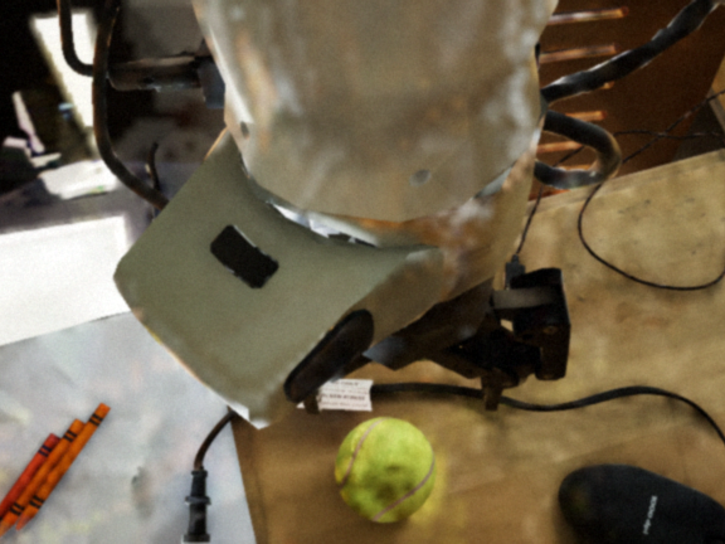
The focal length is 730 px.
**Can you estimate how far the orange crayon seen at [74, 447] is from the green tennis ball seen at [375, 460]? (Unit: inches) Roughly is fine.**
8

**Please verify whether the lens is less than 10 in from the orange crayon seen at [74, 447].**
no

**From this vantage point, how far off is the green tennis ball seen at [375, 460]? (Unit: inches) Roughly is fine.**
17

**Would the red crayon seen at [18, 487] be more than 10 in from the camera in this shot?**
yes

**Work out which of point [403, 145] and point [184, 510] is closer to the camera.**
point [403, 145]

